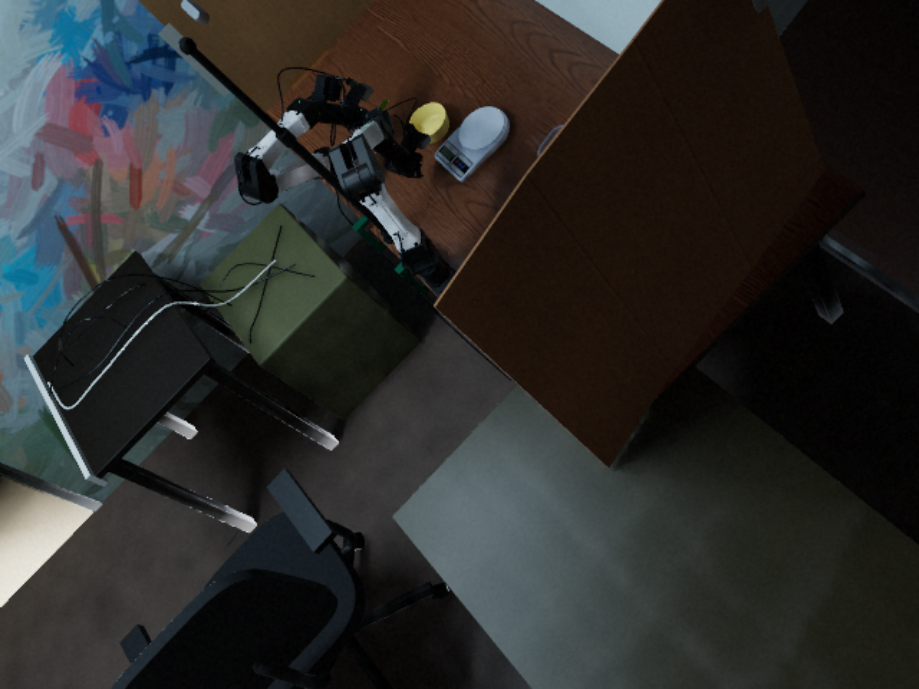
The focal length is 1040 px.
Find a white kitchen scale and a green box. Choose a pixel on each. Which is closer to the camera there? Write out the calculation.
White kitchen scale: at (484, 142), depth ~ 283.9 cm
Green box: at (346, 345), depth ~ 343.5 cm
Comparison: 283.9 < 343.5
Closer to the camera: white kitchen scale
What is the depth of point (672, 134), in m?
1.92
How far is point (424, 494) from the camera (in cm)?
251.0
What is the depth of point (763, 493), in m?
2.14
